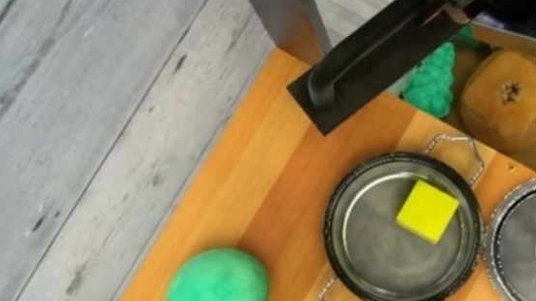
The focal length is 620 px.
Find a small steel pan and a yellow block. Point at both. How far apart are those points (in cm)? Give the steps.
Small steel pan: pixel (368, 208), depth ≈ 42.4 cm
Yellow block: pixel (417, 210), depth ≈ 38.8 cm
Gap across the image ≈ 2.8 cm
Depth gap = 42.4 - 38.8 = 3.6 cm
Straight-line distance = √(gap across the image² + depth gap²) = √(2.8² + 3.6²) = 4.6 cm
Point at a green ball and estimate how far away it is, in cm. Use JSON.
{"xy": [227, 283], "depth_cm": 37.4}
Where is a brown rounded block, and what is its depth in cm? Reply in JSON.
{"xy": [526, 87], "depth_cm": 45.6}
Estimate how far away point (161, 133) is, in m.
0.365
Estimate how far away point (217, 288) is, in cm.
37.2
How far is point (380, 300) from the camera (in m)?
0.387
